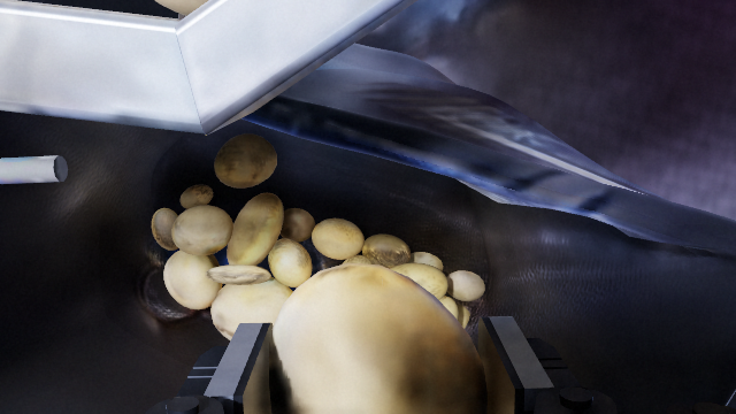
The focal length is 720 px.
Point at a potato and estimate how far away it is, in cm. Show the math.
Position in the image: (284, 266)
Opposite edges: (274, 277), (304, 247)
Span in pixels = √((304 − 274)² + (277 − 247)²) = 42 px
Actual span ≈ 3.2 cm
Distance from the camera = focal length × actual span ÷ span in pixels = 720 × 3.2 ÷ 42 = 54.9 cm
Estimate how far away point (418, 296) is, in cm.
14.2
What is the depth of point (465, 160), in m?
0.300
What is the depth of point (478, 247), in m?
0.558
